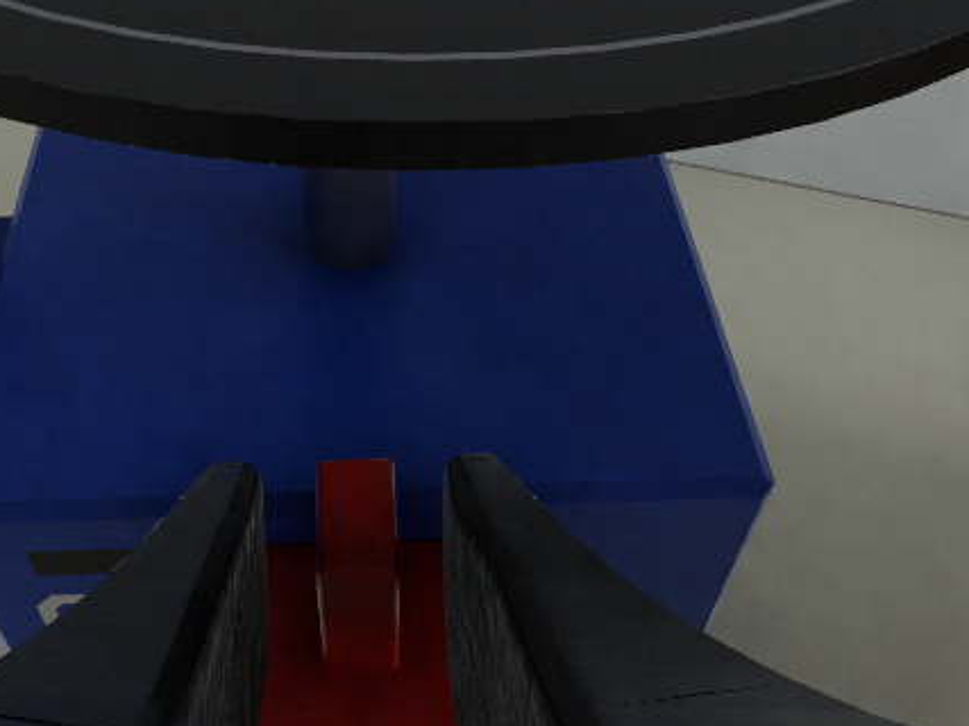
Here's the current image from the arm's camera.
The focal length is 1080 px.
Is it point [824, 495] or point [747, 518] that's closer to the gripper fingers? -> point [747, 518]
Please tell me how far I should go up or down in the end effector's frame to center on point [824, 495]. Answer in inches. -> 3.1 inches down
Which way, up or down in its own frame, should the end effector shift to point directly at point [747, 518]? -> down
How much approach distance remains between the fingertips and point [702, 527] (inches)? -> 0.7 inches
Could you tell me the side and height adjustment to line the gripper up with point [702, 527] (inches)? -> 1.8 inches right; 0.5 inches down
